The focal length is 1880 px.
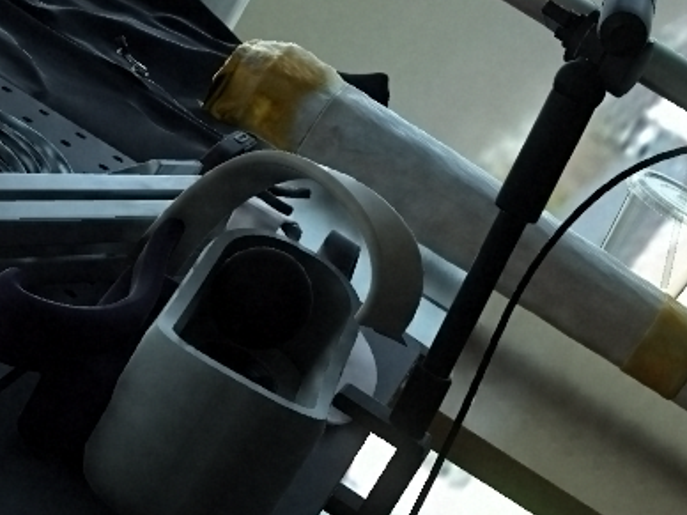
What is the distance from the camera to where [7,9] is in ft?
4.381

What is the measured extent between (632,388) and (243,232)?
58.7 centimetres

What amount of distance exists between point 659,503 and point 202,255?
1.587ft

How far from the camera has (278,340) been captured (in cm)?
86.4

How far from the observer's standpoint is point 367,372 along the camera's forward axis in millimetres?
1025

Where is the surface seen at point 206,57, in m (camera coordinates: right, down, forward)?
(-0.108, -0.157, 1.476)

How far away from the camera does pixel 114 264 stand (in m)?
0.914

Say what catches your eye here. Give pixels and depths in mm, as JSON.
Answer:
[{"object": "grey container", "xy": [222, 374], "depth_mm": 729}, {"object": "white roll", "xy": [682, 344], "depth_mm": 1295}]

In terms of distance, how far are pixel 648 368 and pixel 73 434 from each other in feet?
2.059

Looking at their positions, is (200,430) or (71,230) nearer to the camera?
(200,430)

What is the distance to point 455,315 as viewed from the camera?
0.944 m

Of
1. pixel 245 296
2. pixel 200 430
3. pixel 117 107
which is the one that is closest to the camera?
pixel 200 430

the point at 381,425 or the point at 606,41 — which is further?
the point at 381,425

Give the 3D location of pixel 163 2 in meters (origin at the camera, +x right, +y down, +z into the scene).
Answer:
(-0.145, -0.207, 1.523)

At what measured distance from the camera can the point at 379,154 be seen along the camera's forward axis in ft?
4.297

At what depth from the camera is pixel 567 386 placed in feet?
4.372

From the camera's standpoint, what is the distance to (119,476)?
745 mm

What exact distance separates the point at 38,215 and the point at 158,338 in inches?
5.02
